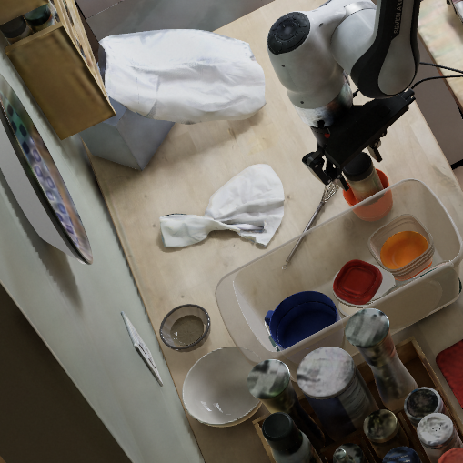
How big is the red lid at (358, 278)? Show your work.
True span ≈ 6.8 cm
Opposite edges: (347, 301), (367, 262)
Span in pixels = √((367 - 347)² + (301 - 262)²) = 44 px
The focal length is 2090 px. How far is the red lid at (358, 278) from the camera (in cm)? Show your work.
Depth = focal length · true span / span in pixels = 2090 · 6.8 / 44 = 323.0 cm
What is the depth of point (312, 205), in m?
3.358
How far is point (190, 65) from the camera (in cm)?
349.2
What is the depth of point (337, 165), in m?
3.064
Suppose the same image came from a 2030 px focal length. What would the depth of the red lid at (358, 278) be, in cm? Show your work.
Depth = focal length · true span / span in pixels = 2030 · 6.8 / 44 = 313.7 cm
